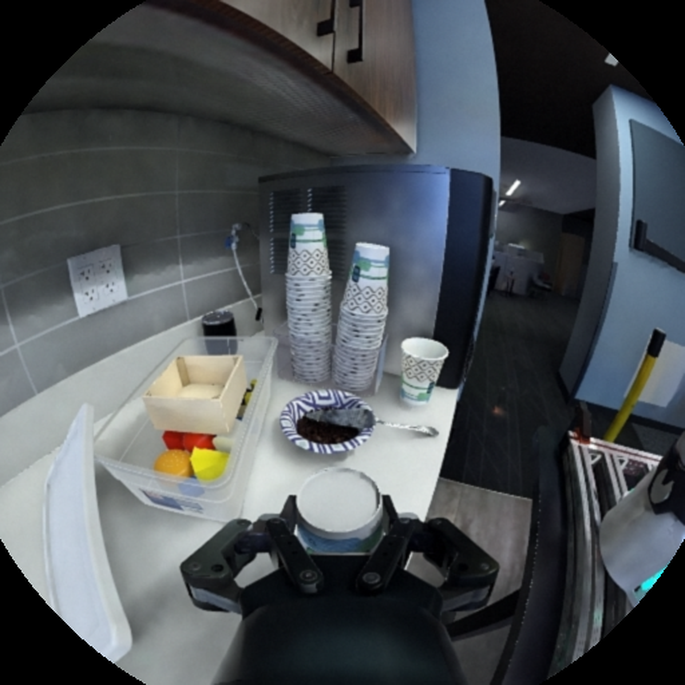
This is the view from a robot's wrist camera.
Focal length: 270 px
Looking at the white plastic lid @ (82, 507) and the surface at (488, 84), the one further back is the surface at (488, 84).
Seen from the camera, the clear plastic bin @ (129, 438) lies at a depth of 28 centimeters.
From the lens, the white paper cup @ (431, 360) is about 44 centimeters away.
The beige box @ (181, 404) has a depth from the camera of 32 centimeters.
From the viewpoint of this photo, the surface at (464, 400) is 190 centimeters away.
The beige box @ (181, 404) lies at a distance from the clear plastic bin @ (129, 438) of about 10 centimeters.
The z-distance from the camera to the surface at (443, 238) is 45 centimeters.
